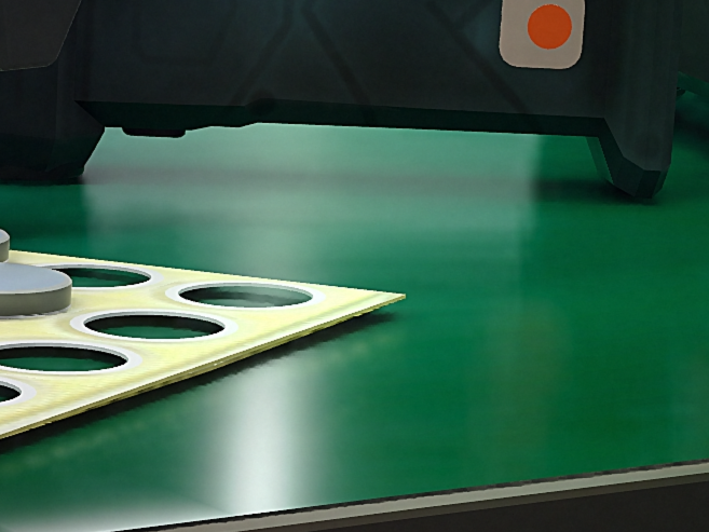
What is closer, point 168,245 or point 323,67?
point 168,245

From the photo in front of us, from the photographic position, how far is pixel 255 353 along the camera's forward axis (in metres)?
0.567

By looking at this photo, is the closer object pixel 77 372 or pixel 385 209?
pixel 77 372

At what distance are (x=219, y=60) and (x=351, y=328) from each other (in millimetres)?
145

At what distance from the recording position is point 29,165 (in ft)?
2.408

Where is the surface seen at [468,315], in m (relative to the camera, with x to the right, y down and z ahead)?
(0.019, 0.008, 0.620)

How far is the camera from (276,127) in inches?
32.93

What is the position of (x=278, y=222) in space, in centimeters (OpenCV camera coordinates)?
(-1.5, -0.8, 70.5)

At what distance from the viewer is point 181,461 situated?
502mm

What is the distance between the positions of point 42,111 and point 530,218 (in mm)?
99

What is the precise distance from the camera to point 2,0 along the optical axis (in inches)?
23.78

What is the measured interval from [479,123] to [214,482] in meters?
0.268

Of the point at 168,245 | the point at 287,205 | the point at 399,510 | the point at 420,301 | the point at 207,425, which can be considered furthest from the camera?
the point at 287,205

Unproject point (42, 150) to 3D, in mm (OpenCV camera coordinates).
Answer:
(-62, -23, 732)

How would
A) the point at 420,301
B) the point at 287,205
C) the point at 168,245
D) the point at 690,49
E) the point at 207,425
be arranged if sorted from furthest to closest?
the point at 690,49 > the point at 287,205 > the point at 168,245 > the point at 420,301 > the point at 207,425

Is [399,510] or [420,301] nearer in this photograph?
[399,510]

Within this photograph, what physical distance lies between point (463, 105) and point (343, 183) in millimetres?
32

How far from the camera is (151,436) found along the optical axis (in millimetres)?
516

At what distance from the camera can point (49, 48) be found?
617 mm

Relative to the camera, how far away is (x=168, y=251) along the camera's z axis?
666 millimetres

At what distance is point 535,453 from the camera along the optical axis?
51.8 centimetres

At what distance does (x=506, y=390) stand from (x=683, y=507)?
5.5 cm

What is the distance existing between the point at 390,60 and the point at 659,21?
5.5cm
